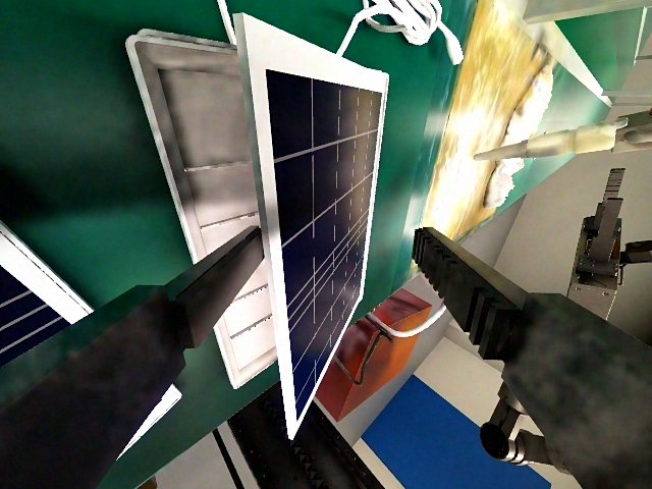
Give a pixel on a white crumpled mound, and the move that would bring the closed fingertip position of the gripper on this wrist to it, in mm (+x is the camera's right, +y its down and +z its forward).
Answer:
[537,90], offset (406, -299, 373)

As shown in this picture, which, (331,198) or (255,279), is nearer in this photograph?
(331,198)

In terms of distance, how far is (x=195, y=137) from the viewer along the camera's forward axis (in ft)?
0.39

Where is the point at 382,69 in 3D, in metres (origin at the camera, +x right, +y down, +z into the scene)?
(0.047, -0.145, 0.201)

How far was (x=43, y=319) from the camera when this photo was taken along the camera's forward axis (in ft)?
0.35

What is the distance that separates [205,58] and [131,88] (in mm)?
35

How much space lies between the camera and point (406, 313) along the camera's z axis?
1.66m

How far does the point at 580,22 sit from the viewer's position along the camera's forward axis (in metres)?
0.56

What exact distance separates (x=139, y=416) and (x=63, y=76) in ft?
0.42

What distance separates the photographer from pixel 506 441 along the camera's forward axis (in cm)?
48.5

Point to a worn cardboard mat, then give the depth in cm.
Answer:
(498,69), 34.9 cm

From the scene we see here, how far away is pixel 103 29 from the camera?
95 millimetres

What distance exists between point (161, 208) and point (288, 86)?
99mm

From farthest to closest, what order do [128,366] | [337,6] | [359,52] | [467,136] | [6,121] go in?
[467,136] > [359,52] > [337,6] > [6,121] > [128,366]

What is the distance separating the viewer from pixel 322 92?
0.10 metres

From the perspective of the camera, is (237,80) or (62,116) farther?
(237,80)

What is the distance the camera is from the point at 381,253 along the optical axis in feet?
1.06

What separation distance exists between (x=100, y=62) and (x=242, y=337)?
0.18m

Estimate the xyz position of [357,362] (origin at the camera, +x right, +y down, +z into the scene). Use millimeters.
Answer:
(176, 665, 1369)
